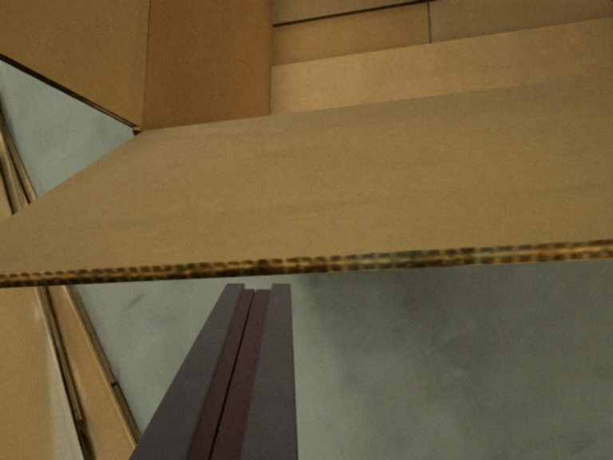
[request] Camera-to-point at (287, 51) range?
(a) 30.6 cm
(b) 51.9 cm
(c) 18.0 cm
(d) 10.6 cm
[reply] (b) 51.9 cm
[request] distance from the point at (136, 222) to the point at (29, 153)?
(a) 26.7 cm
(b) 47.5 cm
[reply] (b) 47.5 cm
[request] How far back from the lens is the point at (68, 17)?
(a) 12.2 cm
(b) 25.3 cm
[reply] (b) 25.3 cm
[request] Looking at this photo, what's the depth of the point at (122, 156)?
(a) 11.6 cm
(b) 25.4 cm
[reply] (b) 25.4 cm
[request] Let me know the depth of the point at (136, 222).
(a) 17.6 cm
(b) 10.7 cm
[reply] (a) 17.6 cm
